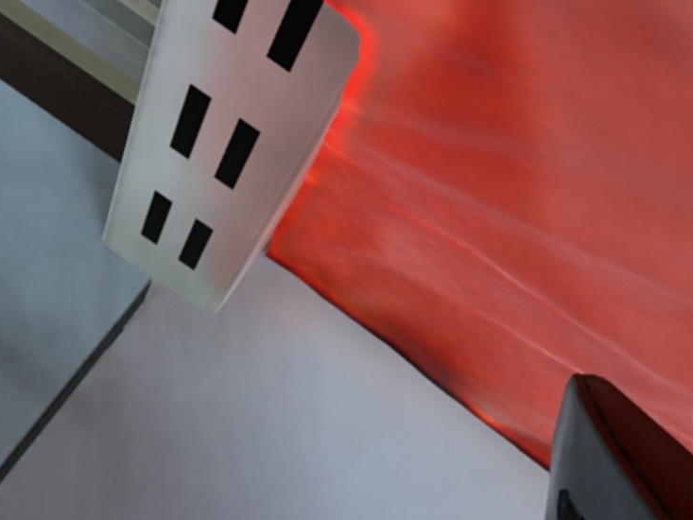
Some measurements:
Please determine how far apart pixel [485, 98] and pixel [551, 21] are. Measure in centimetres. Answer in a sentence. As the crow flies, pixel [485, 98] to pixel [551, 21] is 1.6 centimetres.
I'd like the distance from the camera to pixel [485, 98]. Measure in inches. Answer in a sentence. From where the picture was taken, pixel [485, 98] is about 4.3 inches away.
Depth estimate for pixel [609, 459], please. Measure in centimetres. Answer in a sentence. The distance between the lens and pixel [609, 459] is 7.8 centimetres.
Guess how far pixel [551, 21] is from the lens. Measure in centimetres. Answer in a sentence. Pixel [551, 21] appears at a camera distance of 9.4 centimetres.
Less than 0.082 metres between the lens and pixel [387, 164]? no
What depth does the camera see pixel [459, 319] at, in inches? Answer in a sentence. The estimated depth of pixel [459, 319] from the camera is 7.2 inches.
